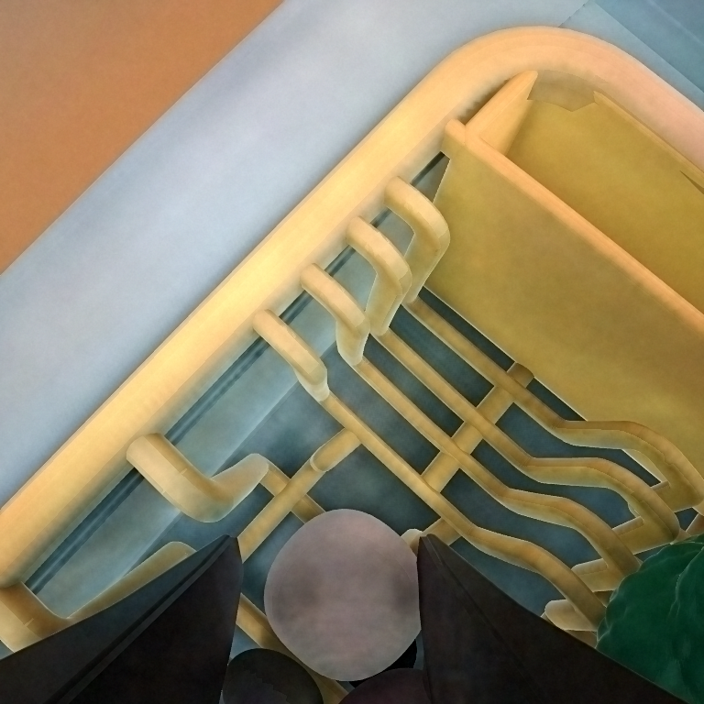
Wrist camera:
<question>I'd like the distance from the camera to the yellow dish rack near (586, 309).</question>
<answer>around 8.7cm</answer>
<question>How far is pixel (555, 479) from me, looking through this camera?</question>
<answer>around 10.3cm</answer>
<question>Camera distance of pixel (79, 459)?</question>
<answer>around 6.8cm</answer>
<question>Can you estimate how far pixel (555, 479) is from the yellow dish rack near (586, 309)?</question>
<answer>around 3.3cm</answer>
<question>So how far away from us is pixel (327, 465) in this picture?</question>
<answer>around 11.0cm</answer>
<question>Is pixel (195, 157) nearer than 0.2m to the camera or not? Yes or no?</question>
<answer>yes</answer>
